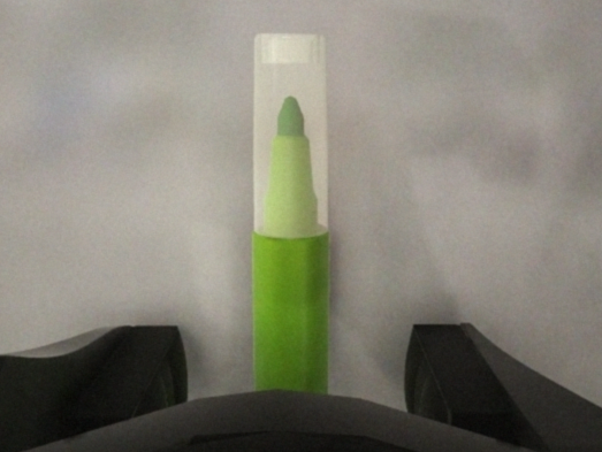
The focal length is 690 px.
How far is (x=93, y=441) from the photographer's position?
2.23 inches

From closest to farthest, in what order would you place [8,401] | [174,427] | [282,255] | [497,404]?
[174,427], [8,401], [497,404], [282,255]

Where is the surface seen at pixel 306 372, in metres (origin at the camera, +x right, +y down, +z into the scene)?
(0.001, 0.027, 0.130)

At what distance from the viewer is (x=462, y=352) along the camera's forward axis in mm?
125

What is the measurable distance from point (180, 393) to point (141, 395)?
0.072 feet

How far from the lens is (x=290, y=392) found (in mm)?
58

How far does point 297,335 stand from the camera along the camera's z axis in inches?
5.04

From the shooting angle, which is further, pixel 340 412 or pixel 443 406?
pixel 443 406

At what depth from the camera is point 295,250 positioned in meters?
0.12

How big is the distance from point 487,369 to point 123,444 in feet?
0.25

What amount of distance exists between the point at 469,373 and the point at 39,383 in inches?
2.63

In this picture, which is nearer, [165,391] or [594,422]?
[594,422]

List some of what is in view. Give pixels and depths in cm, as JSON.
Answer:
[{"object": "green marker pen", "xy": [283, 334], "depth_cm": 12.8}]

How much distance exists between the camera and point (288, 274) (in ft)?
0.41

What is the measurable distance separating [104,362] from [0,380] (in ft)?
0.14

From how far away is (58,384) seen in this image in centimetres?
9.7

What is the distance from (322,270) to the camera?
0.13 metres

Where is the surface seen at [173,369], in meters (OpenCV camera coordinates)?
(-0.023, 0.026, 0.127)
